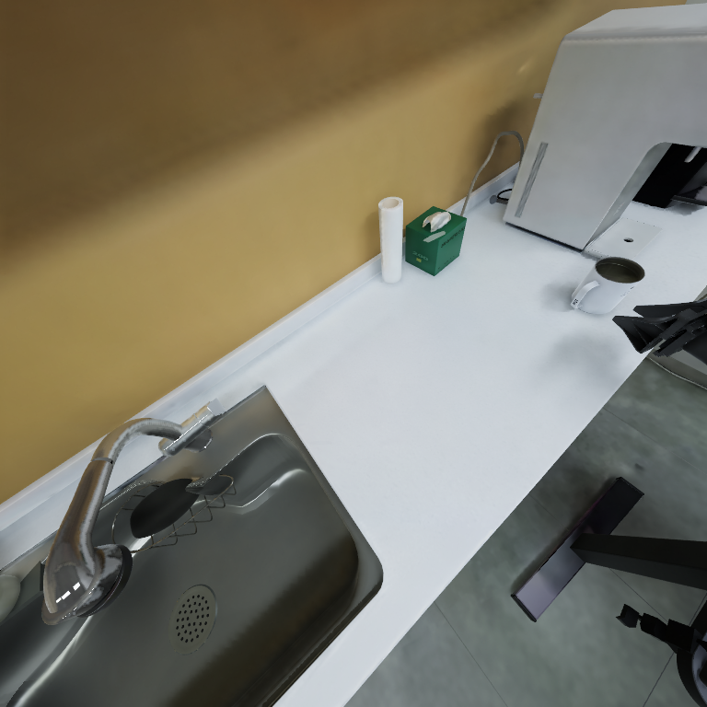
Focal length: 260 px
(1) Taking depth into account, what's the distance between the green tissue box at pixel column 437, row 242 and the white paper towel roll at pixel column 388, row 258?
Solution: 127 mm
(2) I'd like the distance from the camera to the green tissue box at pixel column 437, row 242.
Solution: 651 mm
(3) Camera-wise, the faucet at pixel column 95, row 572 or the white mug at pixel column 592, row 295, which is closer?
Solution: the faucet
